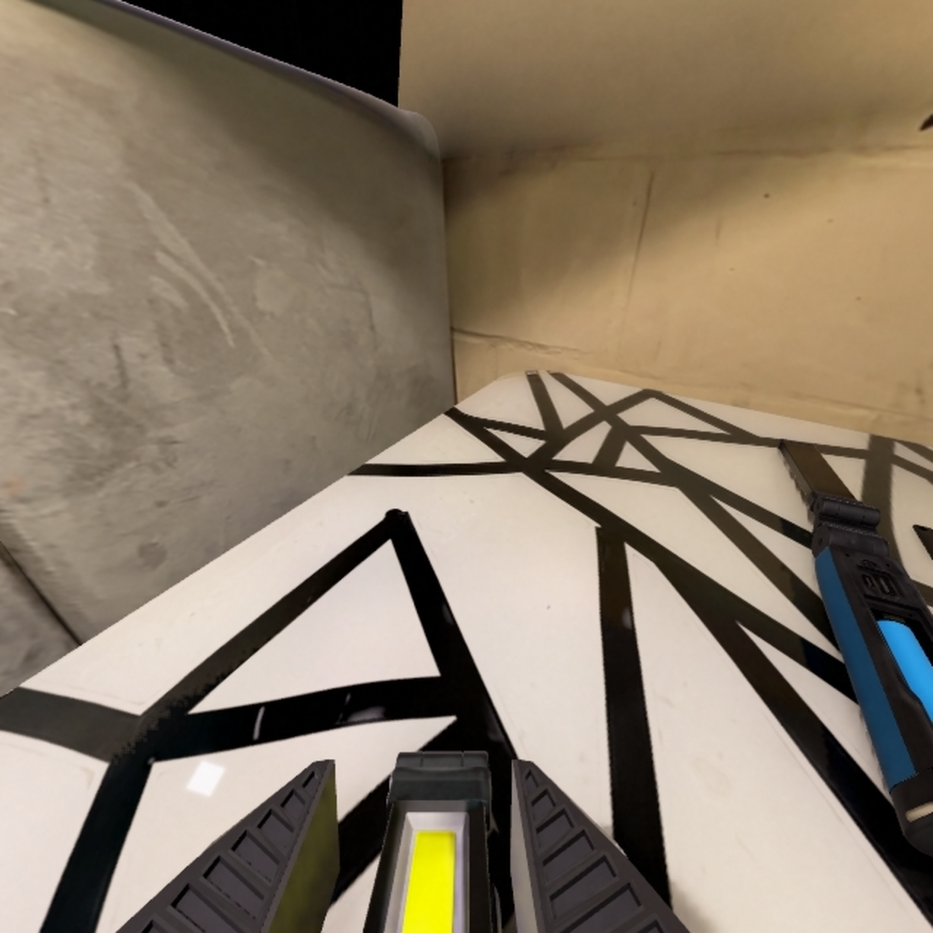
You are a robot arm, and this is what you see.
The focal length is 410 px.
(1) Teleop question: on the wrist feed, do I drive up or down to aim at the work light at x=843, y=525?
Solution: up
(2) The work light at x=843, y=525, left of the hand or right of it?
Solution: right
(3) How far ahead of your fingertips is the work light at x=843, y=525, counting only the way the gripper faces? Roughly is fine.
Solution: 16 cm
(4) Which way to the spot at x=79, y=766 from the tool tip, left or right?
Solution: left
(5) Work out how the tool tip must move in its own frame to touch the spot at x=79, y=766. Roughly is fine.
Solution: 15 cm to the left, 5 cm down, 7 cm forward
